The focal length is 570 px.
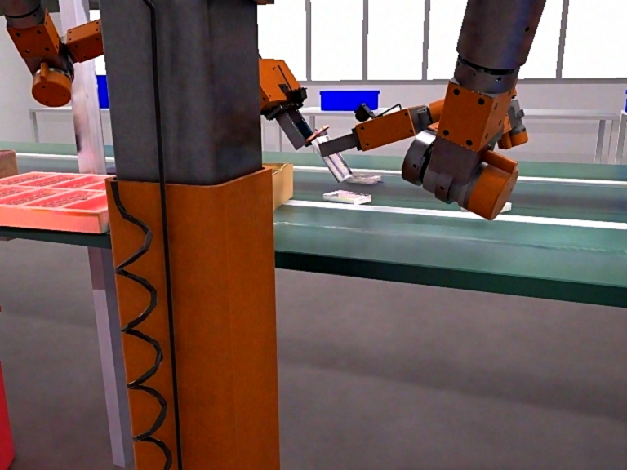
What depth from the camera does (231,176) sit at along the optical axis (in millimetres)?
587

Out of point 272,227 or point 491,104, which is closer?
point 491,104

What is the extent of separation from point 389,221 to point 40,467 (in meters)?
1.19

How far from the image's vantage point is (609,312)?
247.0cm

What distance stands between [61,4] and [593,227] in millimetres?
1147

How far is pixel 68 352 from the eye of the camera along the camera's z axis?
2160mm

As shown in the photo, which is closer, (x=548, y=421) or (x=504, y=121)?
(x=504, y=121)

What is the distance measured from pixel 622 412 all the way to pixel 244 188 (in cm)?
164.0

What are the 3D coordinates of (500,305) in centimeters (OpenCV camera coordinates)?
(84.2, 31.9, 256.1)

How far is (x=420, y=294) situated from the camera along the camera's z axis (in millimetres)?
2695

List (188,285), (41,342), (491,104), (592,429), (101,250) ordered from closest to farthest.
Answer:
(491,104) < (188,285) < (101,250) < (592,429) < (41,342)

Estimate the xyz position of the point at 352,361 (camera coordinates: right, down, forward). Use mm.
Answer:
(141, 460, 2070)

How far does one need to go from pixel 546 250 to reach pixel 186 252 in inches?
20.94

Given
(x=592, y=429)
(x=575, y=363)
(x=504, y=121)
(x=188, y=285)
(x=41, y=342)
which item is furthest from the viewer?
(x=41, y=342)

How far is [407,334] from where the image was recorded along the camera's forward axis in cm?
227.6

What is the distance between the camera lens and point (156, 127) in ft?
1.75

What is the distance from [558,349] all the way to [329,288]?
3.545 feet

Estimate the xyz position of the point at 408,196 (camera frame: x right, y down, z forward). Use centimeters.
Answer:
(20.9, -8.5, 124.8)

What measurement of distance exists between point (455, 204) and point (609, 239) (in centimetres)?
33.8

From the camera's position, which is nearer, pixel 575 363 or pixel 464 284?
pixel 464 284

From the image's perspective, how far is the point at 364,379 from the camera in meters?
1.95

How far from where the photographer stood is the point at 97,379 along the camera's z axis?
196.2 cm

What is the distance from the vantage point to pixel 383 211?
3.525 feet
